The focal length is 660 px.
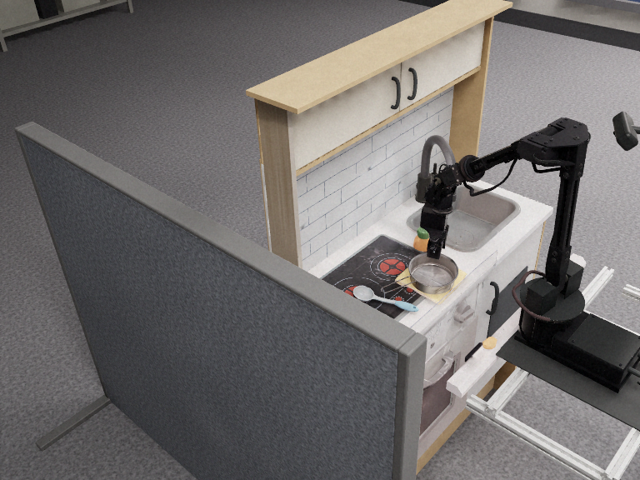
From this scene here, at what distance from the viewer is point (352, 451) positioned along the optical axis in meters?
1.056

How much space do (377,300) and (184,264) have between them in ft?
1.225

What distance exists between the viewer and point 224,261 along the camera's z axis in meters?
1.053

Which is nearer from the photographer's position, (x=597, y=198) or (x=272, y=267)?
(x=272, y=267)

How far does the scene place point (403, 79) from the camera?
1.241 metres

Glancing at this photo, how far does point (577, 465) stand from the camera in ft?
3.234

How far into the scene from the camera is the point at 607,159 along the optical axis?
294.1cm

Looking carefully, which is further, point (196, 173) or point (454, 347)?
point (196, 173)

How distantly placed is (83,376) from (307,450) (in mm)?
1087

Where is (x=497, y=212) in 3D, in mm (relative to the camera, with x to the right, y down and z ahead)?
(418, -66, 1559)

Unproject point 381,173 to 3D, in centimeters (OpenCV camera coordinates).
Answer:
(13.3, -14.3, 142.7)

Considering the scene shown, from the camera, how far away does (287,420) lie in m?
1.166

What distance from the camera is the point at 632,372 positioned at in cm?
104.6

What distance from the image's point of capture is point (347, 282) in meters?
1.314

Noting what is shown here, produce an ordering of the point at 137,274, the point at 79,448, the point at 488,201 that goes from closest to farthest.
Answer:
1. the point at 137,274
2. the point at 488,201
3. the point at 79,448

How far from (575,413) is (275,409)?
1.033 meters

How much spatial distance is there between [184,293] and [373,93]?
502 millimetres

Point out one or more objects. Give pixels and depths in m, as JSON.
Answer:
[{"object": "silver metal pan", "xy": [432, 273], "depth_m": 1.309}]
